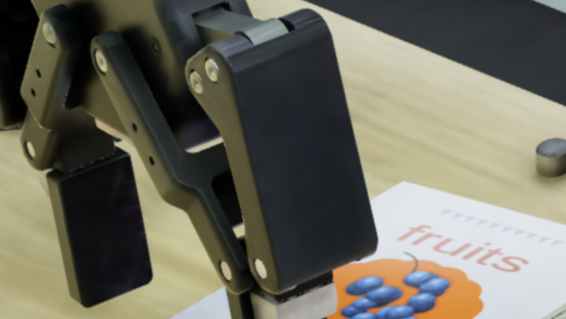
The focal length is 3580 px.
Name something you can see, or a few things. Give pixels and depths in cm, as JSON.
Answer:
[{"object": "small metallic cylinder", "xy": [561, 161], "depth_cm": 99.6}]

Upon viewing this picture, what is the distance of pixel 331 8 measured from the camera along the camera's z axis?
8.694 ft

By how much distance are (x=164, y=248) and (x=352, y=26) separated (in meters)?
0.132

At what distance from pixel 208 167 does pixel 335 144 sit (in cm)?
3.8

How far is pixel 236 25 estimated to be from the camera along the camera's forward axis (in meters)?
0.801

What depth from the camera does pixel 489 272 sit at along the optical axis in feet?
3.014

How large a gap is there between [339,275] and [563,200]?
0.088 m

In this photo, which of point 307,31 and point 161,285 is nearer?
point 307,31

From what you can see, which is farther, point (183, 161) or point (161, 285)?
point (161, 285)

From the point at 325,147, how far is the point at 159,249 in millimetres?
188

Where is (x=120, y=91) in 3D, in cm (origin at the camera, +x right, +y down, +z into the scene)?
(-3.8, -1.6, 82.7)

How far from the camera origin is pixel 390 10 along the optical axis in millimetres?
2644

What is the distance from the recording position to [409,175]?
3.295 feet

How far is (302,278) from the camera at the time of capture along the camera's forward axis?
0.799 m

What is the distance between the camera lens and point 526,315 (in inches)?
35.21

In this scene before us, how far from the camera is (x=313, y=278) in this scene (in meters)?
0.817

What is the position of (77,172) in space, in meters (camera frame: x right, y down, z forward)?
(-0.052, 0.003, 0.902)
